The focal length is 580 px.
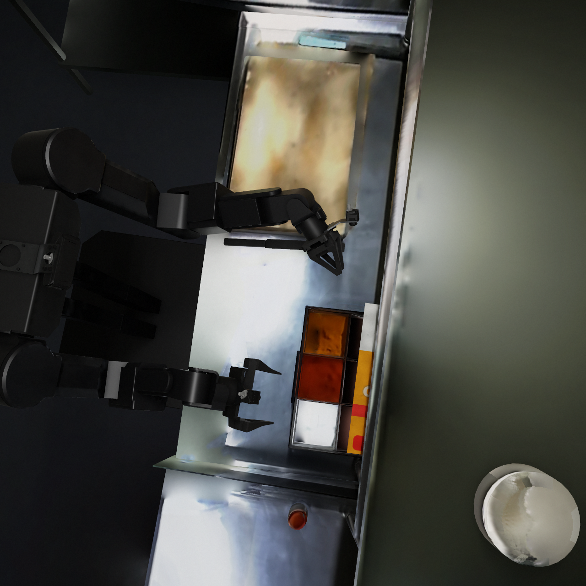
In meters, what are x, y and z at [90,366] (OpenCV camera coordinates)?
(-0.415, 0.151, 1.188)

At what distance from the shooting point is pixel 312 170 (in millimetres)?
1442

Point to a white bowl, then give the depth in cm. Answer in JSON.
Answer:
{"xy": [517, 519], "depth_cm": 56.8}

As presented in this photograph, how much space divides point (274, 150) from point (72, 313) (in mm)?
648

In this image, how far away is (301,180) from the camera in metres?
1.440

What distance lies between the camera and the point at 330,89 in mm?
1473

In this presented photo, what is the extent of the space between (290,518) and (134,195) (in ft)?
2.563

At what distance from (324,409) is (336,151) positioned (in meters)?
0.636

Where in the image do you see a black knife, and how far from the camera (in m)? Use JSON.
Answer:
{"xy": [252, 242], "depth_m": 1.452}

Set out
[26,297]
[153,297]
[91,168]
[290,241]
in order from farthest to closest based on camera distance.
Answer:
[153,297] → [290,241] → [91,168] → [26,297]

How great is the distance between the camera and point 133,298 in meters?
1.836

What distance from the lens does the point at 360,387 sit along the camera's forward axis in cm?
129.0

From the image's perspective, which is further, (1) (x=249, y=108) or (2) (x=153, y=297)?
(2) (x=153, y=297)

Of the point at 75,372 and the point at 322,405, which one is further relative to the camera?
the point at 322,405

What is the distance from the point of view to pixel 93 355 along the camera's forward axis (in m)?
2.114

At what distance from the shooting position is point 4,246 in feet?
3.333

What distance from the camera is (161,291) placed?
84.12 inches

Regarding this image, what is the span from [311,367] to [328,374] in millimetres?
42

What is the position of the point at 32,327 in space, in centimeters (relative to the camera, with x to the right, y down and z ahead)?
(-45.4, 6.0, 100.8)
